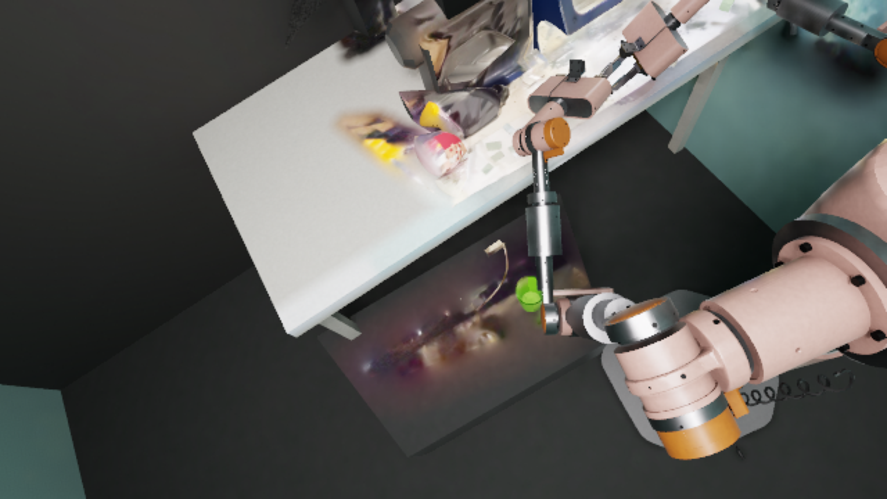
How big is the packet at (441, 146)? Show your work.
True size ~ 10.9 cm
Edges: (420, 163), (456, 136)
Apparent size = sqrt((456 - 420)**2 + (163 - 136)**2) = 45 px
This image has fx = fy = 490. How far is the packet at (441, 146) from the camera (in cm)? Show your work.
Depth = focal length * true size / apparent size = 490 * 10.9 / 45 = 118.7 cm
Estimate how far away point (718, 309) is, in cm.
50.3
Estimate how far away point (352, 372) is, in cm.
155.5
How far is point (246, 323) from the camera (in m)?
1.965
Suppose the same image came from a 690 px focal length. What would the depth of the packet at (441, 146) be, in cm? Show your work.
Depth = focal length * true size / apparent size = 690 * 10.9 / 45 = 167.1 cm
